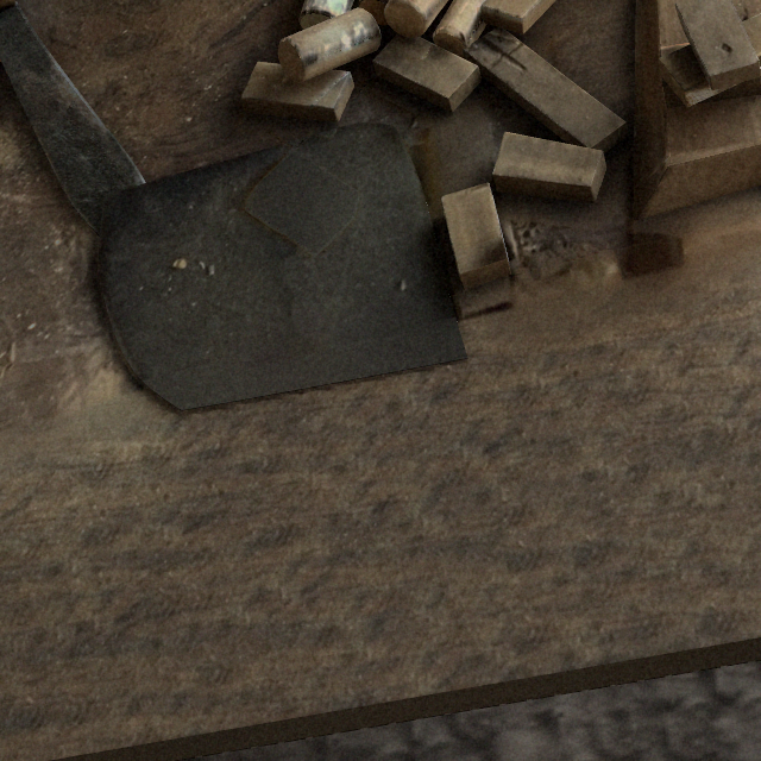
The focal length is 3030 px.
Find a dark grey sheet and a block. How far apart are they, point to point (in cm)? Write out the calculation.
Dark grey sheet: pixel (226, 295), depth ~ 137.2 cm
Block: pixel (403, 54), depth ~ 141.7 cm
Difference in the image plane ~ 14.0 cm
Depth difference = 141.7 - 137.2 = 4.5 cm
Total distance = sqrt(difference in the image plane**2 + depth difference**2) = sqrt(14.0**2 + 4.5**2) = 14.7 cm
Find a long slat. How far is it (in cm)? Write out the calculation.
Location: (547, 85)
Opposite edges: (529, 112), (560, 72)
Apparent span = sqrt((560 - 529)**2 + (112 - 72)**2) = 51 px
Physical span ~ 2.3 cm
Depth = focal length * physical span / apparent span = 3030 * 2.3 / 51 = 136.6 cm
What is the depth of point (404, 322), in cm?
134.3
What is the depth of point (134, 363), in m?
1.36
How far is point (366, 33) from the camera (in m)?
1.42
